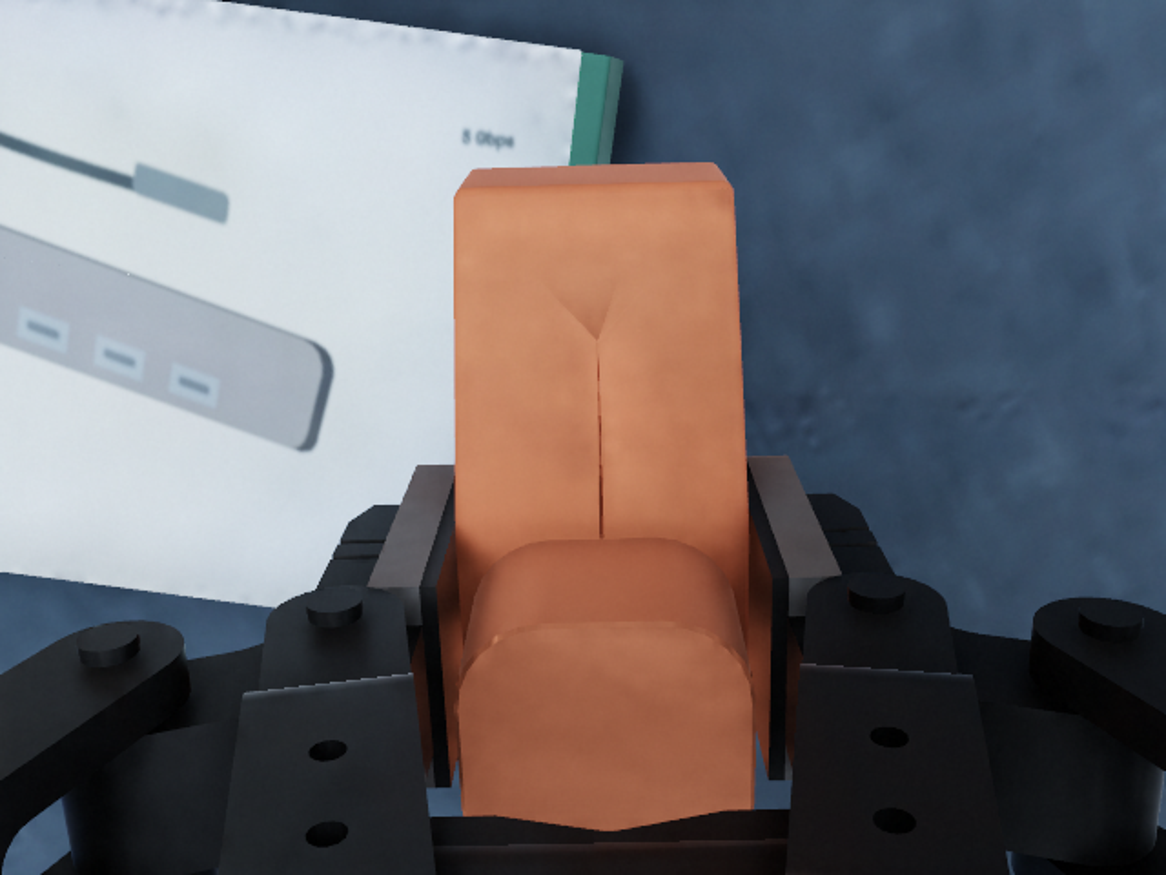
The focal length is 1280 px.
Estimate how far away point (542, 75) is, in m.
0.225
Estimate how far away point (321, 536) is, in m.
0.248
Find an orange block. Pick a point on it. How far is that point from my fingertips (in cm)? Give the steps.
Where the fingertips would meet: pixel (604, 555), depth ~ 15.2 cm
Orange block: pixel (585, 502), depth ~ 13.5 cm
Forward = object depth - fingertip depth = 13.5 - 15.2 = -1.7 cm
Right of the fingertips ~ -0.2 cm
Down from the fingertips ~ -0.7 cm
Straight-line distance = sqrt(forward**2 + right**2 + down**2) = sqrt((-1.7)**2 + (-0.2)**2 + (-0.7)**2) = 1.8 cm
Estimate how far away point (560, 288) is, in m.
0.139
